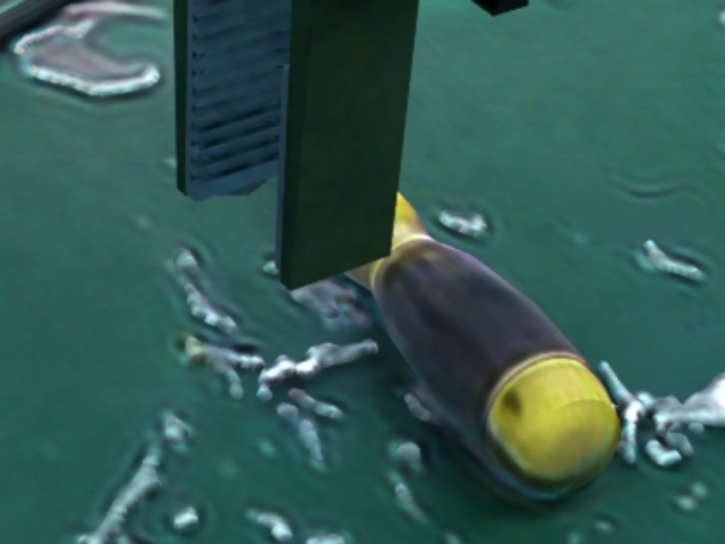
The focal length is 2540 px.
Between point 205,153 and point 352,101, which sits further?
point 205,153

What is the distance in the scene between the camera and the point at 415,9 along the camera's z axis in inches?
18.26

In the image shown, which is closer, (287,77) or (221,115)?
(287,77)

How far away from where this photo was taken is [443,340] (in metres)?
0.506

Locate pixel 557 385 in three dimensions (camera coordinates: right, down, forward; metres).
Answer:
(0.037, 0.022, 0.487)

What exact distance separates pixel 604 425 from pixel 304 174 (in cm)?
7.7

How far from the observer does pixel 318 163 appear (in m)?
0.472

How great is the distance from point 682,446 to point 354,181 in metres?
0.090

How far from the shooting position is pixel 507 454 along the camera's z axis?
490 millimetres

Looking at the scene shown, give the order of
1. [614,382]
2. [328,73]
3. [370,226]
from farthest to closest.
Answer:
[614,382] > [370,226] > [328,73]

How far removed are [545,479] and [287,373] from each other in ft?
0.216

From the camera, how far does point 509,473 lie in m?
0.497

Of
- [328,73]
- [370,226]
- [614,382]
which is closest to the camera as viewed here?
[328,73]

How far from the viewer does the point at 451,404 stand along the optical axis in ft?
1.653

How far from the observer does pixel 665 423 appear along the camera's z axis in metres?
0.519

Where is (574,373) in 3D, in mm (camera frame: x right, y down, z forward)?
(41, 20, 491)

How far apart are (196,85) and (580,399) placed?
0.314 feet

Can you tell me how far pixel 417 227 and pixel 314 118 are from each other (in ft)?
0.284

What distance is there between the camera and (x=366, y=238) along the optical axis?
1.612 ft

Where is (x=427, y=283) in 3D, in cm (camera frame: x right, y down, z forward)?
(1.3, 0.2, 51.9)

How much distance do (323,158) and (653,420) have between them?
9.8 centimetres

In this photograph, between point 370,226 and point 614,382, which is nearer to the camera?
point 370,226

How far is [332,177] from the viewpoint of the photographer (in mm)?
476
